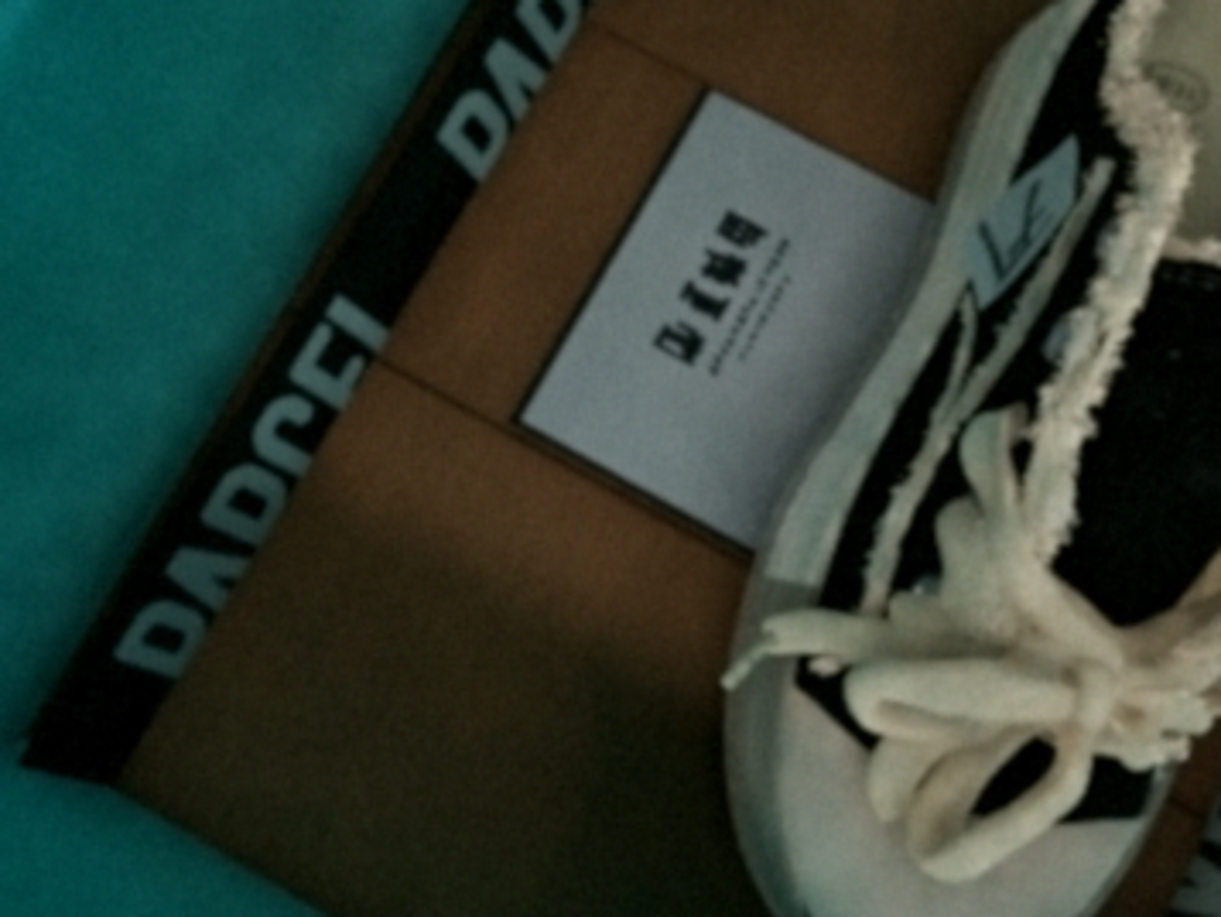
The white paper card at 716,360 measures 7.6 cm across.
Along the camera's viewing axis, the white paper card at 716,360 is 25.5 cm out.
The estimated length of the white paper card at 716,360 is 11.0 cm.
